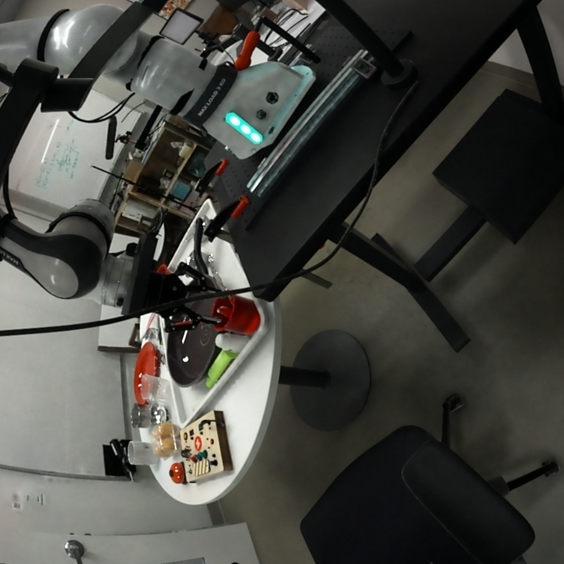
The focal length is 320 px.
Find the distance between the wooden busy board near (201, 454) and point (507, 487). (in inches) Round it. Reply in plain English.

Close to 28 inches.

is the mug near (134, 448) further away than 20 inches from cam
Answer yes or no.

Yes

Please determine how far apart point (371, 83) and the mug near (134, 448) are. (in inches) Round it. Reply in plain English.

The distance is about 45 inches.

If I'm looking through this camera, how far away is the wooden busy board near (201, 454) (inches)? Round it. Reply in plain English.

Roughly 26 inches.

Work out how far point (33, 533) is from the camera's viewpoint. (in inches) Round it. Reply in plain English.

Roughly 30 inches.

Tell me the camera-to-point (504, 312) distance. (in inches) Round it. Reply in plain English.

About 36 inches.

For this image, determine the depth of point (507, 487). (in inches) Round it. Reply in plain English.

Roughly 18 inches from the viewpoint.

